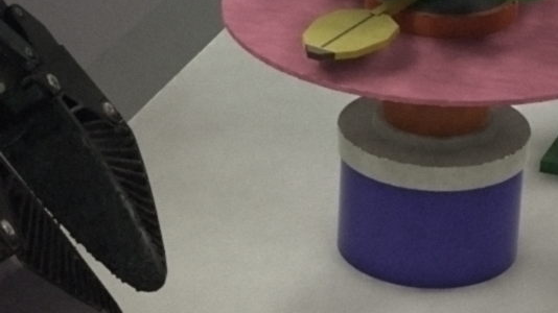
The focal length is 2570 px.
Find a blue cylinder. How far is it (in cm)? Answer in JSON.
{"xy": [455, 234], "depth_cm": 114.6}
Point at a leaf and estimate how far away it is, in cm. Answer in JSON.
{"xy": [339, 29], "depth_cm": 108.1}
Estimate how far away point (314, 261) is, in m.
1.18
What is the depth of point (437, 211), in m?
1.14
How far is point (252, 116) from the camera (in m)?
1.32
